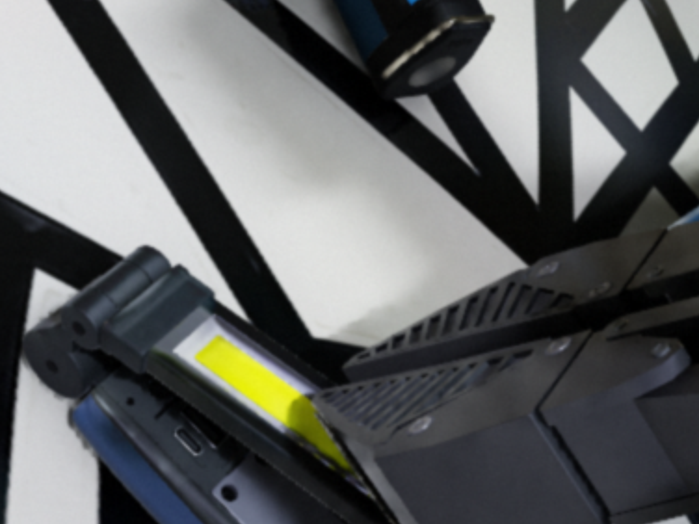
How far away does the point at 177,517 sit from the point where this was shot? (Unit: inches) 11.3
What's the z-distance of the point at 257,307 from the camera? (Unit: inches) 13.7
What's the spatial distance between the point at 149,196 and the point at 177,517? (Unit: inches) 4.2
Let me know how far beyond the point at 144,381 the point at 220,227 sits along the viewing direction. (Unit: inches) 2.5
Depth estimate for the point at 261,498, please. (Unit: inches) 11.4
